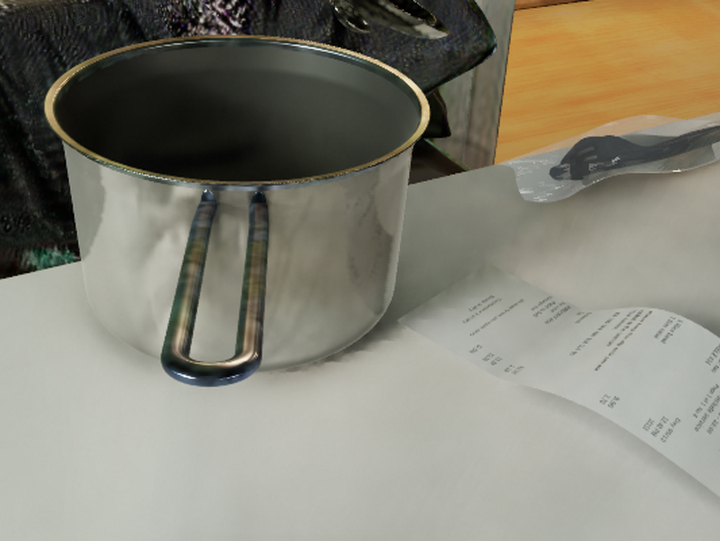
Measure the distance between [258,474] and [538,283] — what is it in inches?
8.03

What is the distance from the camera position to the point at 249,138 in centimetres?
52.9

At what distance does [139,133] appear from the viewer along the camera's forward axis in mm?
499

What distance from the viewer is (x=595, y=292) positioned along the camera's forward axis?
506 mm

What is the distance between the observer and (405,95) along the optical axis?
461mm

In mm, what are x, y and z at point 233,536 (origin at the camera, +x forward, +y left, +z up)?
(351, 47, -98)

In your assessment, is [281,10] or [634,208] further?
[281,10]

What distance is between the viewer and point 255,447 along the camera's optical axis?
392 mm

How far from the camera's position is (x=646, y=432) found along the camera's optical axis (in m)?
0.396

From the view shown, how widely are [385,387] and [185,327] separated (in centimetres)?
17.6

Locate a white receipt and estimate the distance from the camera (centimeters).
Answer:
[659,375], 42.0 centimeters

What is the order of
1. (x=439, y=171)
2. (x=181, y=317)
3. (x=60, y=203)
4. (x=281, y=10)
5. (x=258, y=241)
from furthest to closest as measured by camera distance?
(x=439, y=171) > (x=281, y=10) > (x=60, y=203) > (x=258, y=241) > (x=181, y=317)

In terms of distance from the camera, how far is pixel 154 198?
37.5 cm

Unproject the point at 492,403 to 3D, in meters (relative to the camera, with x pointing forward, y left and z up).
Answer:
(0.424, -0.059, -0.060)

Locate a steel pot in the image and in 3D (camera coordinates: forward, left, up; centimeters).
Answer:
(268, 142), at (53.0, 5.1, 7.1)

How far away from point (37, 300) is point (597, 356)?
10.73 inches

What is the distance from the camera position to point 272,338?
0.413m

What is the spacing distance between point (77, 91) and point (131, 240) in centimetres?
9.9

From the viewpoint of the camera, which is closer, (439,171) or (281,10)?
(281,10)
